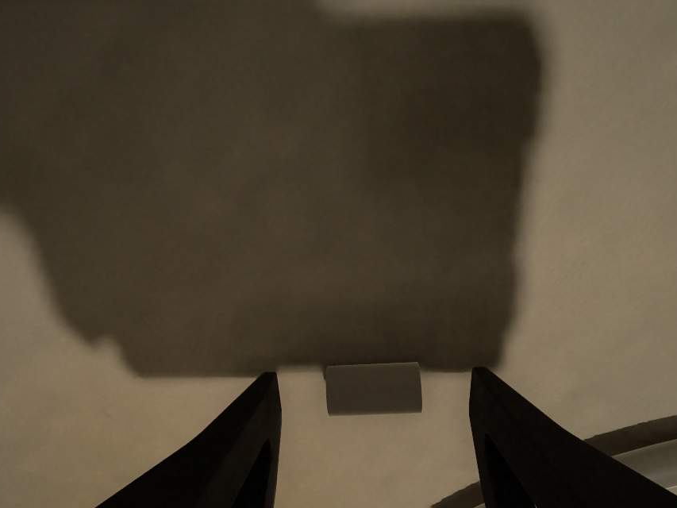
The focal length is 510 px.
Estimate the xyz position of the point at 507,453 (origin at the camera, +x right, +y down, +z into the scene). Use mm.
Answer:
(30, 36, 89)

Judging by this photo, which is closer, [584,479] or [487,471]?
[584,479]

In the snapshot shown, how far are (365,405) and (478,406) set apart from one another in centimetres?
2.6

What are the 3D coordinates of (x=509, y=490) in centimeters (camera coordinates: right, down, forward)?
(3.4, 4.7, 9.9)

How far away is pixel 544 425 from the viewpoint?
0.272 ft

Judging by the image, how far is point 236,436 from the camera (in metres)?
0.084

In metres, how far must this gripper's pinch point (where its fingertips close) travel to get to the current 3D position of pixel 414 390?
0.009

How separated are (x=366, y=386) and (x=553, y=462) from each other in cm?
5.2

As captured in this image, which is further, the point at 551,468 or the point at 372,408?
the point at 372,408

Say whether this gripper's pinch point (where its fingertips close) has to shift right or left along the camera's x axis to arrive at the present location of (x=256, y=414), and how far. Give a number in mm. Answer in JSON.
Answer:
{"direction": "left", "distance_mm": 24}

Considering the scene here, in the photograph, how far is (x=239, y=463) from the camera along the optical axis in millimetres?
85

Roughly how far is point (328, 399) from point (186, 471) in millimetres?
49

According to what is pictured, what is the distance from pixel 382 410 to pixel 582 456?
0.053m

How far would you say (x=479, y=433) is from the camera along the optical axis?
0.109m

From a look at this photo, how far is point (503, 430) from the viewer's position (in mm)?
91

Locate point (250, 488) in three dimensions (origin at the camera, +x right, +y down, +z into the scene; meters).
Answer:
(-0.018, 0.048, 0.103)

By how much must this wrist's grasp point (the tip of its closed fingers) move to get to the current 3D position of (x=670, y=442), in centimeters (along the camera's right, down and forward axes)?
(7.7, 1.7, 1.1)

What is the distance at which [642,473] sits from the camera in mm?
128

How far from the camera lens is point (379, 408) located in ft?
0.388

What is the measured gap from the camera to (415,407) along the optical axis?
0.386ft

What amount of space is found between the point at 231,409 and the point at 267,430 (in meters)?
0.013

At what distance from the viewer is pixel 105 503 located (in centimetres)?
6.6
